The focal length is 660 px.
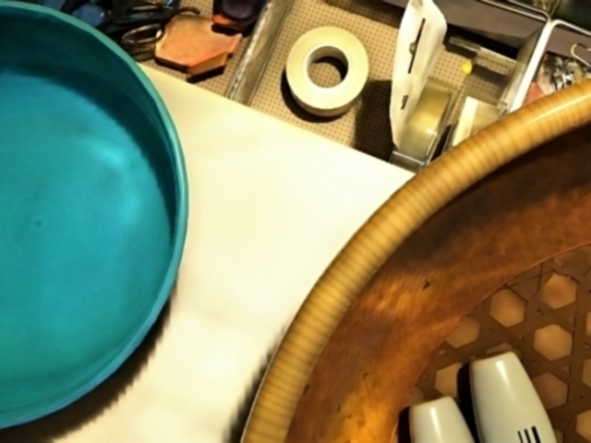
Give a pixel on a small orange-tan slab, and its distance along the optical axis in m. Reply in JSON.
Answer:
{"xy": [217, 64], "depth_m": 0.416}

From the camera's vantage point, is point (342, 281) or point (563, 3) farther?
point (563, 3)

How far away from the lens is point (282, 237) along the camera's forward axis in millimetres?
208

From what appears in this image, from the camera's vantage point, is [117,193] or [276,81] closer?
[117,193]

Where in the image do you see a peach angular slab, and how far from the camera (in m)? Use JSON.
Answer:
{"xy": [201, 41], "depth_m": 0.422}

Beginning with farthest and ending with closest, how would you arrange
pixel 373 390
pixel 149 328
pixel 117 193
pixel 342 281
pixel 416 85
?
pixel 416 85 → pixel 117 193 → pixel 373 390 → pixel 149 328 → pixel 342 281

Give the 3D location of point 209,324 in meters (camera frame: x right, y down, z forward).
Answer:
(-0.027, 0.032, 0.207)

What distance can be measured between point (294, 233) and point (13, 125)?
3.88 inches

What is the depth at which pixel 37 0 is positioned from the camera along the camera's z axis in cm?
42.4

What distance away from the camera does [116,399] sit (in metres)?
0.207

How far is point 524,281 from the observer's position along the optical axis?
19.3 centimetres

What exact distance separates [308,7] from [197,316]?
0.916ft

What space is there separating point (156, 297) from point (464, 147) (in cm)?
8.5

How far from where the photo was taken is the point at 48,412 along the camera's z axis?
16.7 centimetres

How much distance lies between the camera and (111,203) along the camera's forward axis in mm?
209

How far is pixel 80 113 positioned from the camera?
0.212 metres

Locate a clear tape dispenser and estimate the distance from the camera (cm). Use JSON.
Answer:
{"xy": [412, 94], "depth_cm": 34.5}

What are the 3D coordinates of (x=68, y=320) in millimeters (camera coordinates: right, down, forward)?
(-71, 31, 206)

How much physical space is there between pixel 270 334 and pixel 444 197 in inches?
3.24

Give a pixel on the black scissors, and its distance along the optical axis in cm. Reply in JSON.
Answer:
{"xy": [120, 19], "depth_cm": 41.5}

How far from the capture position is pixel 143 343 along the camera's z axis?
0.683 feet
